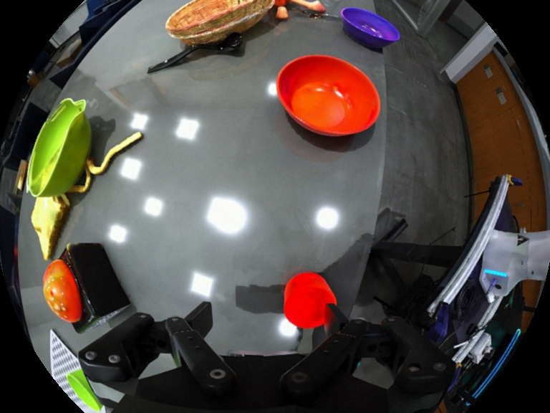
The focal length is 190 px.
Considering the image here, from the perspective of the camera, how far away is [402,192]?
1.18 m

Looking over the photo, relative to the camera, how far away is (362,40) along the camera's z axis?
10.48 inches

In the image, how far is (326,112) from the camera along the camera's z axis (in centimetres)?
25.1

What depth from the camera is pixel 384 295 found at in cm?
108.7

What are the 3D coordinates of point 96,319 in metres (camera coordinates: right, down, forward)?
(-0.228, 0.144, 0.140)

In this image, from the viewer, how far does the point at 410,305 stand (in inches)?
12.98

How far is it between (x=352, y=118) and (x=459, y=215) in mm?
1799

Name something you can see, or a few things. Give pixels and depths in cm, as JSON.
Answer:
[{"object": "purple bowl", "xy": [363, 25], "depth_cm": 28.8}, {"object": "red measuring cup", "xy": [311, 305], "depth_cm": 21.6}, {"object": "green bowl", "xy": [64, 159], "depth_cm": 16.3}, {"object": "red bowl", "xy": [319, 95], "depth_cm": 25.5}, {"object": "brown wicker basket", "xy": [239, 26], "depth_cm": 23.8}, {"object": "yellow plush toy", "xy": [56, 214], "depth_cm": 19.9}]

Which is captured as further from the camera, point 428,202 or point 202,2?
point 428,202

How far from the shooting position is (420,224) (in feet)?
3.78

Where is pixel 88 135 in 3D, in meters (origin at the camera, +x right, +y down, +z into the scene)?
(-0.330, -0.126, 0.211)

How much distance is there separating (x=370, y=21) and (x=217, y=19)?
36.4 centimetres

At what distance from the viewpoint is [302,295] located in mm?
215

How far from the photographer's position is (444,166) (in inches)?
47.93

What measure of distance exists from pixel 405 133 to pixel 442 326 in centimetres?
151.7

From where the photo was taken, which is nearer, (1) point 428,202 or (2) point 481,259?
(2) point 481,259

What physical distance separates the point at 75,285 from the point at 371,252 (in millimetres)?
1210

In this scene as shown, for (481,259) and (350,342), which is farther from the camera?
(481,259)
